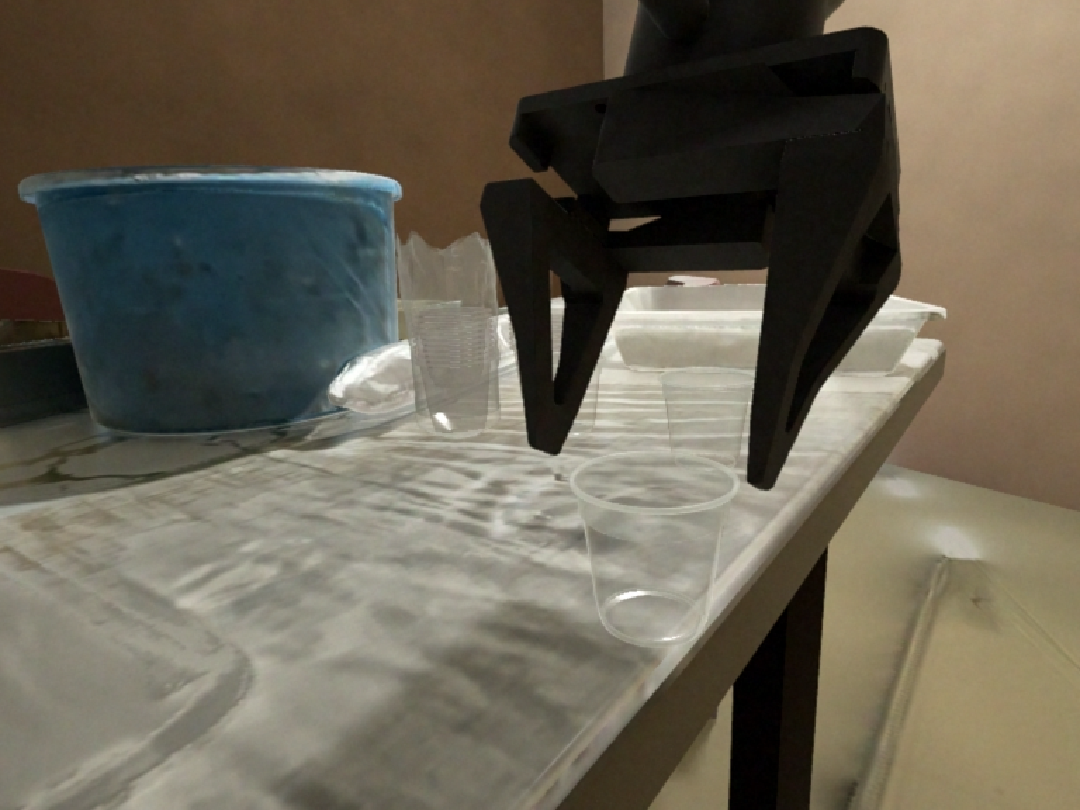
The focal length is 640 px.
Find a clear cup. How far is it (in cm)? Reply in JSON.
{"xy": [656, 568], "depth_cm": 16.5}
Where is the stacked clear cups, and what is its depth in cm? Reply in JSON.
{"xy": [461, 279], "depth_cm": 34.9}
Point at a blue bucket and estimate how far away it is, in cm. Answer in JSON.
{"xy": [287, 308], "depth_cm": 40.9}
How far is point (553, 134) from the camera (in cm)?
19.7
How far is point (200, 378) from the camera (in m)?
0.399
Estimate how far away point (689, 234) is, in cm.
20.4
